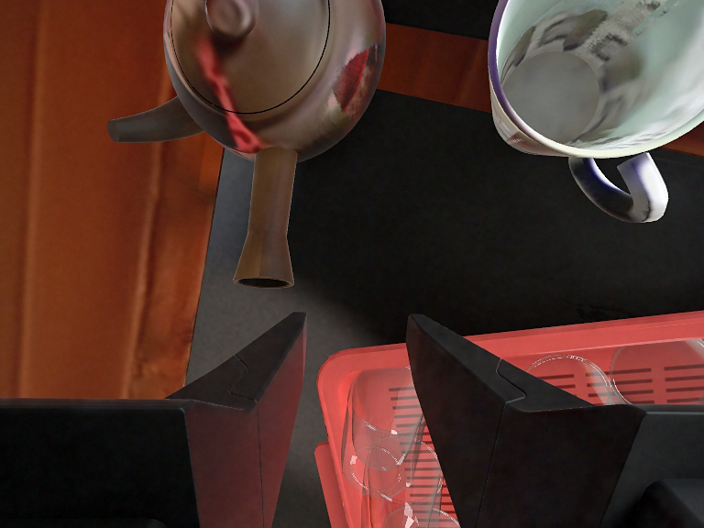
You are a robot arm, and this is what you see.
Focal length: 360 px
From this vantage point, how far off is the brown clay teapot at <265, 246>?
16.3 cm.

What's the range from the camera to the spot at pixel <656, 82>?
15.1 cm.

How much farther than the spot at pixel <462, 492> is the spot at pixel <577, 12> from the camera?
8.6 cm.

